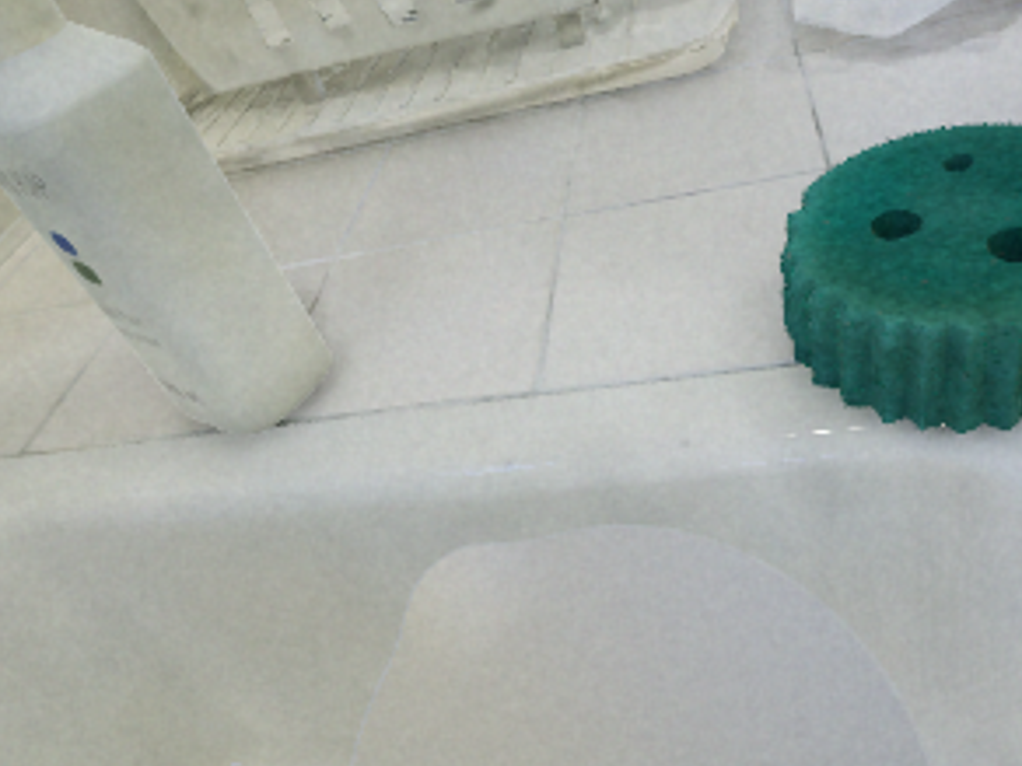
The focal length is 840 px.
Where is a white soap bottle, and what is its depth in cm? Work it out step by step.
Pixel: (124, 131)
Edge pixels: (21, 53), (300, 398)
Apparent size = √((300 - 21)² + (398 - 53)²) = 444 px
Real size ≈ 13.8 cm
Distance from the camera = focal length × real size / apparent size = 840 × 13.8 / 444 = 26.1 cm
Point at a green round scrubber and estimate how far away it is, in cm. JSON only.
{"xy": [960, 250], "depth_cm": 22.8}
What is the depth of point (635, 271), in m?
0.325
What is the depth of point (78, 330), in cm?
41.5
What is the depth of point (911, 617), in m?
0.286
